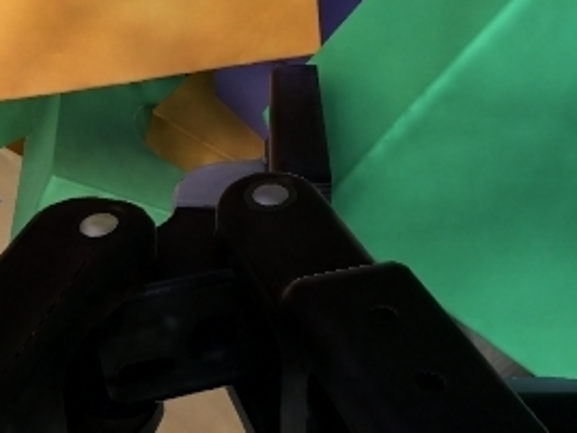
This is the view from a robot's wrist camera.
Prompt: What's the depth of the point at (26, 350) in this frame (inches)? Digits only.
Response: 3.8

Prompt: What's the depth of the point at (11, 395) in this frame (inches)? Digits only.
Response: 3.6

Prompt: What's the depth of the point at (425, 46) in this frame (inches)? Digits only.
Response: 5.7

